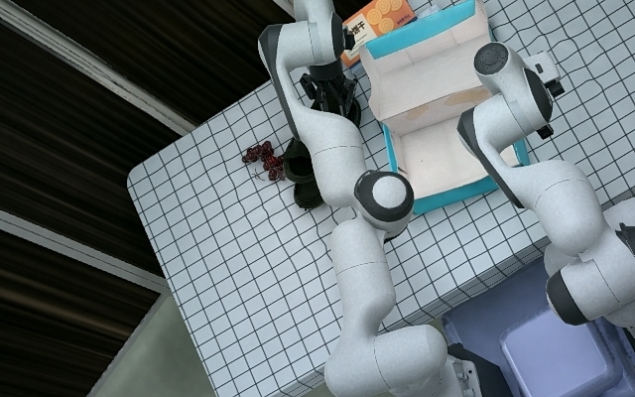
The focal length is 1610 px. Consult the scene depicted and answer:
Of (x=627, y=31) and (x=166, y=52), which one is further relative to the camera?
(x=166, y=52)

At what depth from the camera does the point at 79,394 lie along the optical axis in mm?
4559

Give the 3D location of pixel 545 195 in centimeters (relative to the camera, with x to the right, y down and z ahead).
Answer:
(39.5, -0.6, 278.8)

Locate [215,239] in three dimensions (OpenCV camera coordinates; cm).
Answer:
(-24.2, 9.8, 383.2)

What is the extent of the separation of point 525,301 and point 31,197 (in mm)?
1219

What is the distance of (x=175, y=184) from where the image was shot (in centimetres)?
391.2

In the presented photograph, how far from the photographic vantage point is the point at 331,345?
11.980 feet

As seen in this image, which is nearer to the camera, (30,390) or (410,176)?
(410,176)

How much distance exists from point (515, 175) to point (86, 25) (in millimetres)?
1209

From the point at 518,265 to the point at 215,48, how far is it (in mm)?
921

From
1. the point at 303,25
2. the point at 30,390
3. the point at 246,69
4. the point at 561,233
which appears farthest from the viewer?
the point at 30,390

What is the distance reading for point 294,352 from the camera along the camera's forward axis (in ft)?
12.08

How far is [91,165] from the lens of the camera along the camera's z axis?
157.37 inches

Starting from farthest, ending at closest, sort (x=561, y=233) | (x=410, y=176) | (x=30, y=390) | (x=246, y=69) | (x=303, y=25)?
(x=30, y=390)
(x=246, y=69)
(x=410, y=176)
(x=303, y=25)
(x=561, y=233)

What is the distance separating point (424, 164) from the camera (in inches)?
144.46

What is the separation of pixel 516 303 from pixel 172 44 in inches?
40.69

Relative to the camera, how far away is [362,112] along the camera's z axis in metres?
3.76

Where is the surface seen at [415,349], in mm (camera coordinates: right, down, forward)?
(191, 296, 3149)

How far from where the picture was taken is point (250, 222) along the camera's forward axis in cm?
380.7

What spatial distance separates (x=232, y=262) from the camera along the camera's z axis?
3.80 m

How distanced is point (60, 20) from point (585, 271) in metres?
1.42

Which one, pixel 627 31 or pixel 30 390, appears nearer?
pixel 627 31

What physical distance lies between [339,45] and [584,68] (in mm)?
579
